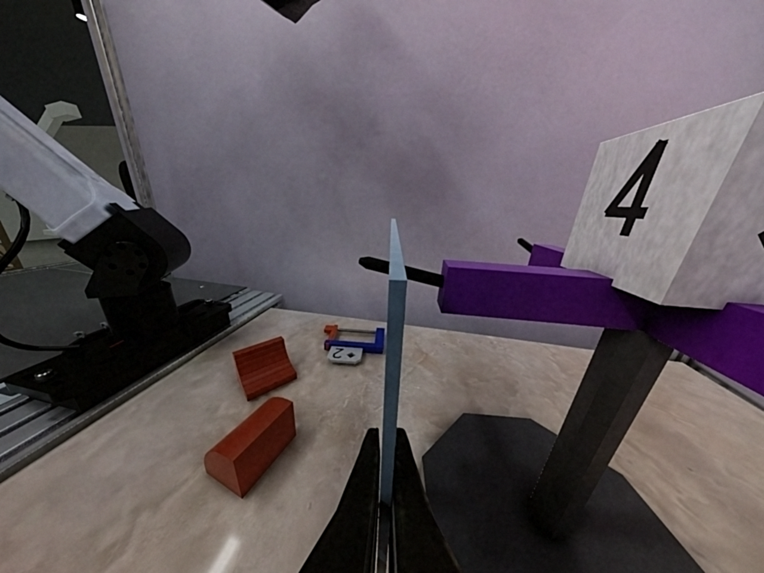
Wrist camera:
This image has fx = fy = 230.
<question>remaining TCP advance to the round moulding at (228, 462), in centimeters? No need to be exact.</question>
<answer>Roughly 4 centimeters.</answer>
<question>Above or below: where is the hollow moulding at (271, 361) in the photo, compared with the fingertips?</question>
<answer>Above.</answer>
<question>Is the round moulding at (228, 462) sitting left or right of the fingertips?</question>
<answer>Left.</answer>
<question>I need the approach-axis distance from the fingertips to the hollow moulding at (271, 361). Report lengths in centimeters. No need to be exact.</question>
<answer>Roughly 16 centimeters.</answer>
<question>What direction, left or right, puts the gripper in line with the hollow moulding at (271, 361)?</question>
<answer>Left.</answer>
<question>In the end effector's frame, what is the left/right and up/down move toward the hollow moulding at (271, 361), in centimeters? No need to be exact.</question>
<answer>14 centimeters to the left, then 9 centimeters down.</answer>
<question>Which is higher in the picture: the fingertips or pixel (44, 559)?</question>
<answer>The fingertips.</answer>
